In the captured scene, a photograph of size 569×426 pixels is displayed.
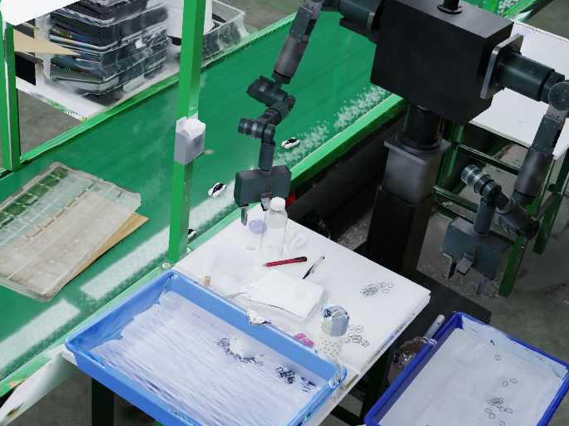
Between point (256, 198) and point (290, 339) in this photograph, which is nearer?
point (290, 339)

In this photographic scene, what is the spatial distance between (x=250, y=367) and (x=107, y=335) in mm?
355

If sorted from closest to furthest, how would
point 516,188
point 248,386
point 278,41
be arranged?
1. point 248,386
2. point 516,188
3. point 278,41

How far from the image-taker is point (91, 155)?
9.892 feet

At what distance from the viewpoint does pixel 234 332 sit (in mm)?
2377

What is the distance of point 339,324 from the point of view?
2251mm

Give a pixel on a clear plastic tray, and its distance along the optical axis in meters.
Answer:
[37, 245], 2.578 meters

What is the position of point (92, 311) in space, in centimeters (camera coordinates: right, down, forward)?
(-48.9, 25.2, 245.5)

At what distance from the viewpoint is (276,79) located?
283.5 centimetres

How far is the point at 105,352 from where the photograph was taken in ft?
7.454

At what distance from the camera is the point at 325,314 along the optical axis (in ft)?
7.423

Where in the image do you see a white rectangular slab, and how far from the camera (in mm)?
[276, 284], 2529 mm

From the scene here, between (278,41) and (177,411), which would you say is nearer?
(177,411)

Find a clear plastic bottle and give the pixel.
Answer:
[275, 245]

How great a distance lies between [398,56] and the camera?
104.03 inches

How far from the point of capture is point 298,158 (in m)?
3.146

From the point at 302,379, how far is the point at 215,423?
0.825ft

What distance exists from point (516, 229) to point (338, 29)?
1.733m

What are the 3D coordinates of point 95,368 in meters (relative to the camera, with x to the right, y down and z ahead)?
(-0.434, 0.357, 2.210)

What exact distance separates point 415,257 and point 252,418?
1.065m

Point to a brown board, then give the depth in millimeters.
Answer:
[126, 226], 2742 millimeters
